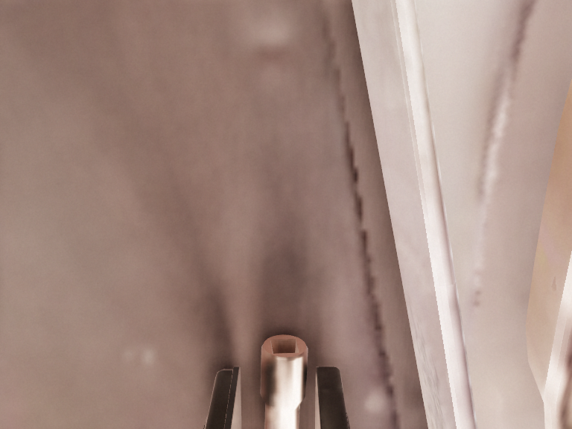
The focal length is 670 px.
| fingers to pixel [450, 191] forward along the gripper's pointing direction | 0.008 m. |
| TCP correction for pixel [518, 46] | Right by 0.060 m, up by 0.092 m. |
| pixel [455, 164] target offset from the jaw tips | Right by 0.045 m, up by 0.062 m, forward by 0.008 m. |
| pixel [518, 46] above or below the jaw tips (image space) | Above. |
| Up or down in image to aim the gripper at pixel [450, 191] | Up. |
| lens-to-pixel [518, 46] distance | 0.165 m. |
